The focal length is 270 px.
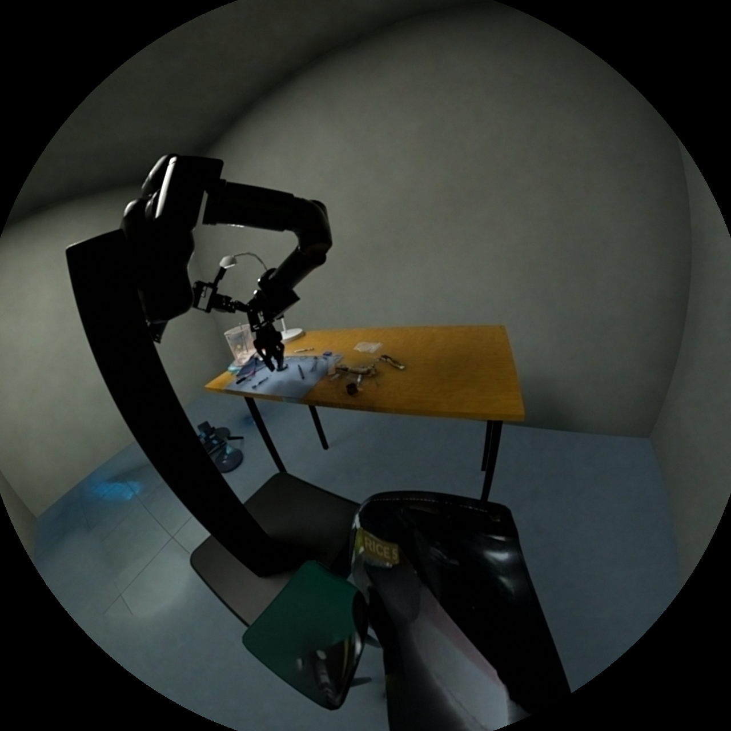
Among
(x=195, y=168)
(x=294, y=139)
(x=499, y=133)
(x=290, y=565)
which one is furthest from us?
(x=294, y=139)

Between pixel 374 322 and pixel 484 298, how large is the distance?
74.3 cm

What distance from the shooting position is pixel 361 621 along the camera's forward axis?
407 mm

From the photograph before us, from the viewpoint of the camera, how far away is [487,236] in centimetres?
116.4

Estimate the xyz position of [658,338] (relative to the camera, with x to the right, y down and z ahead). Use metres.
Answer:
(1.597, -0.148, 0.809)

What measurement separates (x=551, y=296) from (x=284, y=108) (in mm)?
2209

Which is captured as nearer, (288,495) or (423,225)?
(288,495)

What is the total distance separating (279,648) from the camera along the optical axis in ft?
1.11

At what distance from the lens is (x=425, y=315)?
5.120ft

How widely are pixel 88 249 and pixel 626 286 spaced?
1957mm

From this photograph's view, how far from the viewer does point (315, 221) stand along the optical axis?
1.560 feet

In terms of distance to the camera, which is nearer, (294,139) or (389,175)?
(389,175)

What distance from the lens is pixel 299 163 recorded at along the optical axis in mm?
1458

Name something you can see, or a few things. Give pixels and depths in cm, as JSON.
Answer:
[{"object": "green stool", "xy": [289, 638], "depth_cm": 36.7}]

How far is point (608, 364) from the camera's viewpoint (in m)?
1.05

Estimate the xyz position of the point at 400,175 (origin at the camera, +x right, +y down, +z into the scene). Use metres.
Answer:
(0.193, -1.061, 1.222)

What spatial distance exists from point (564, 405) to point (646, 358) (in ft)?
2.00

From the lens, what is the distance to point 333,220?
1.56 m
